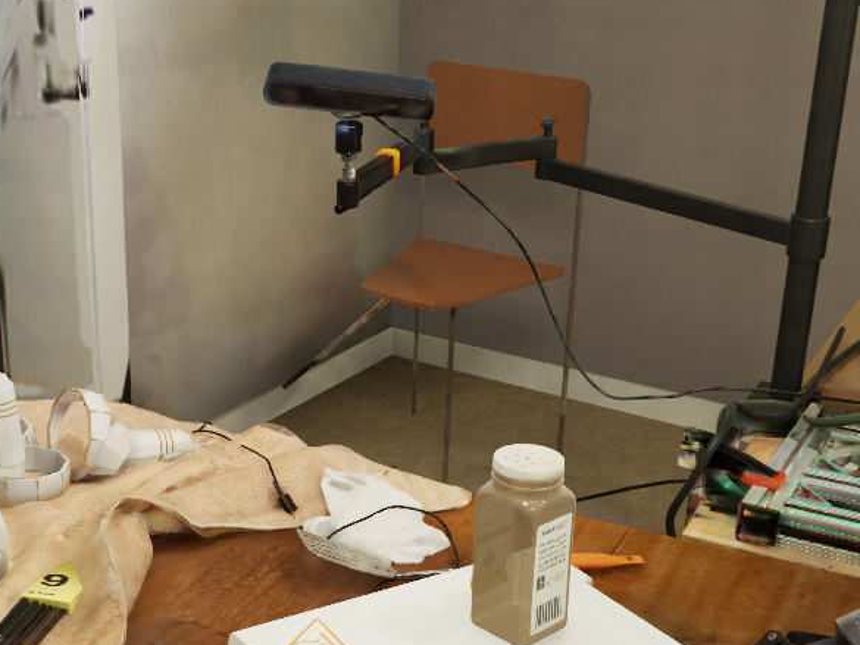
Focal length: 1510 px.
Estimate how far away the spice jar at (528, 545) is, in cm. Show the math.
Actual size ≈ 5.4 cm
Opposite edges: (473, 543), (571, 548)
Size in pixels = √((571 - 473)² + (548 - 543)²) = 98 px
Depth = focal length × actual size / size in pixels = 1510 × 5.4 / 98 = 83.2 cm
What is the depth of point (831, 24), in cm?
155.7
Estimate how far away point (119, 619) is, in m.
1.191
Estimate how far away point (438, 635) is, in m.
0.853
